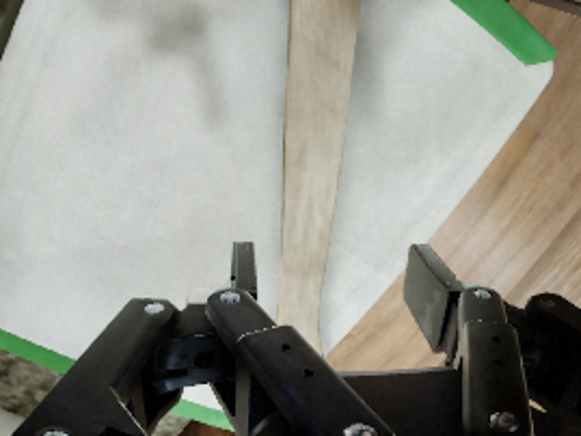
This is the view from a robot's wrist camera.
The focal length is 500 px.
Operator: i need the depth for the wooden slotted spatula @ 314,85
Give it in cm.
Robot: around 17.7 cm
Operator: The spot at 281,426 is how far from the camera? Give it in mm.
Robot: around 83 mm
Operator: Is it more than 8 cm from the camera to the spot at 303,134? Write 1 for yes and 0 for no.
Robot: 1
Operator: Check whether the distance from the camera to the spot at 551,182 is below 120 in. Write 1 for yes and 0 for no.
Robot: 1
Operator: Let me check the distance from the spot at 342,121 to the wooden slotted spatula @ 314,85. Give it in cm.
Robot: around 1.9 cm
